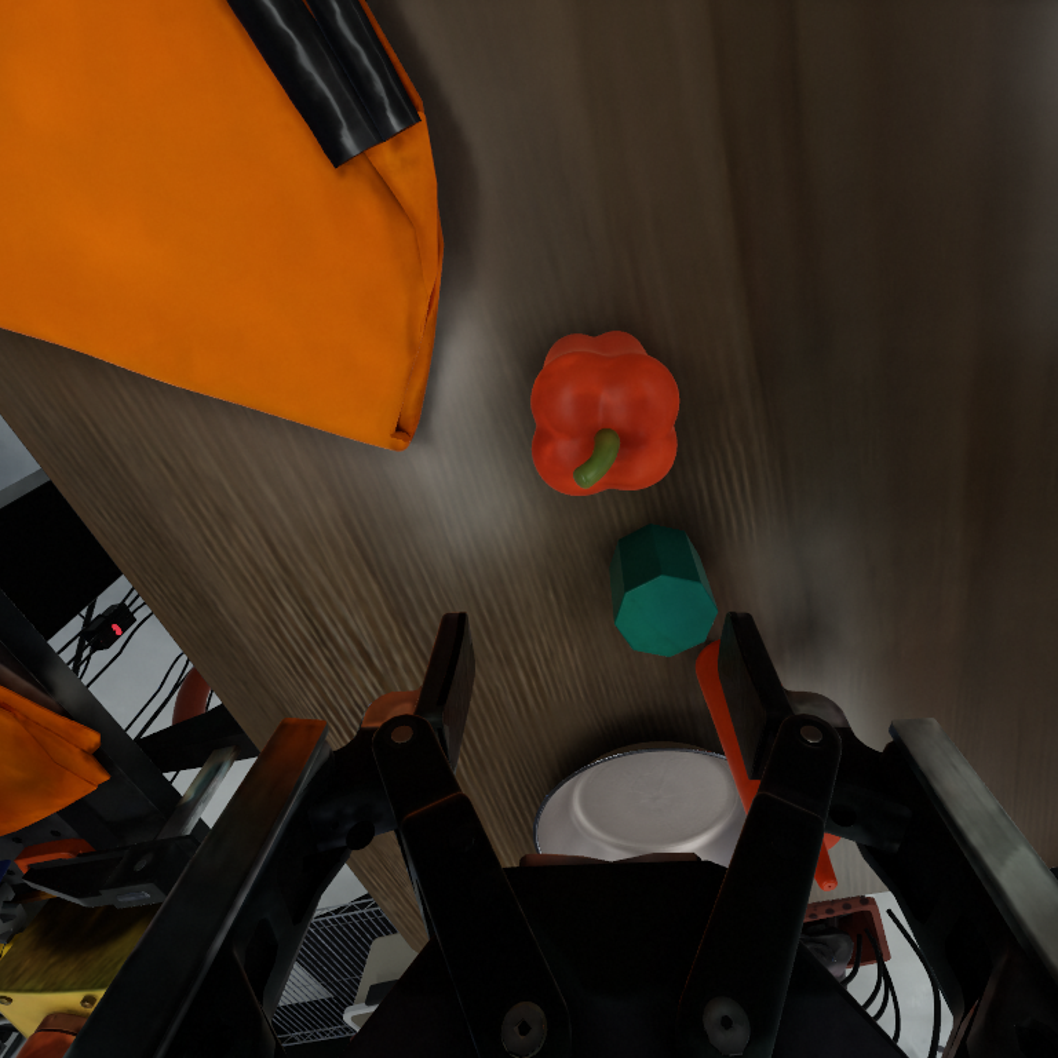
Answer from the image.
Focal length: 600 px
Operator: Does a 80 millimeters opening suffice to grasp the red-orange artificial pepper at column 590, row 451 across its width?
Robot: yes
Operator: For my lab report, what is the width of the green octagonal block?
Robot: 40 millimeters
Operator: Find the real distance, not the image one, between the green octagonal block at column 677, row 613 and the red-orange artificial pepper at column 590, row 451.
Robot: 83 millimeters
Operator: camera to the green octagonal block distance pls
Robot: 230 millimeters
